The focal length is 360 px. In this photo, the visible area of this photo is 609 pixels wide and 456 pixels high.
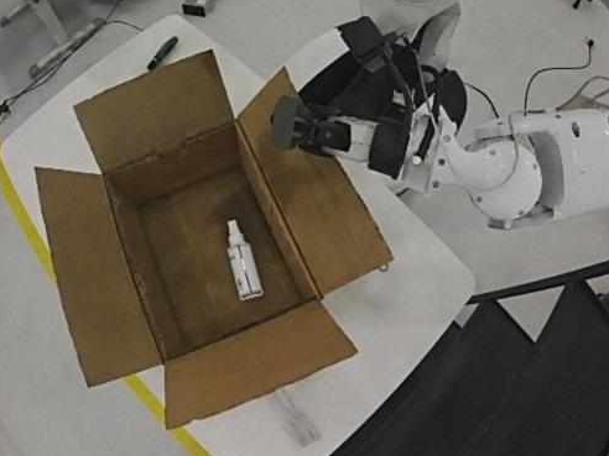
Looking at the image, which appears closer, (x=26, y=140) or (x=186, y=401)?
(x=186, y=401)

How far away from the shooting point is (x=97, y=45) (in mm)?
1484

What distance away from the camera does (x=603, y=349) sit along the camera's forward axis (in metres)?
0.570

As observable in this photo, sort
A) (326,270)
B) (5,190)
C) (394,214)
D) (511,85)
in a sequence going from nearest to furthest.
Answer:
(326,270) → (394,214) → (5,190) → (511,85)

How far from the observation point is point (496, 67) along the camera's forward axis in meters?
1.687

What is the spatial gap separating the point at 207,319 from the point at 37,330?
1030mm

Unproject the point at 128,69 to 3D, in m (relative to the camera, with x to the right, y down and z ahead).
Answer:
(-0.418, -0.380, 0.729)

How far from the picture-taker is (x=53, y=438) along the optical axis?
0.982m

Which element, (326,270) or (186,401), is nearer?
(186,401)

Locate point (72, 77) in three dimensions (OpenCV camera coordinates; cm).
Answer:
(-114.9, -75.2, 141.7)

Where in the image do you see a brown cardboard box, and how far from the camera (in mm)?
[173,148], 532 mm

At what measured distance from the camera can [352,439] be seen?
1.104 m

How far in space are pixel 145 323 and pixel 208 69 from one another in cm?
37.4

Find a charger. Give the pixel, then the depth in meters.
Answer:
(196, 0), 1.529 meters

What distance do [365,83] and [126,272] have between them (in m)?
1.021

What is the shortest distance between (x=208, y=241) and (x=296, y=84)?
681mm

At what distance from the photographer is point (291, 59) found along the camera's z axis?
1137 millimetres

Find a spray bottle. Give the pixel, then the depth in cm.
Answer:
[244,266], 58.8 cm

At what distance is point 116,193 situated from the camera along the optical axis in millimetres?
517

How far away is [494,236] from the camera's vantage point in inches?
54.76
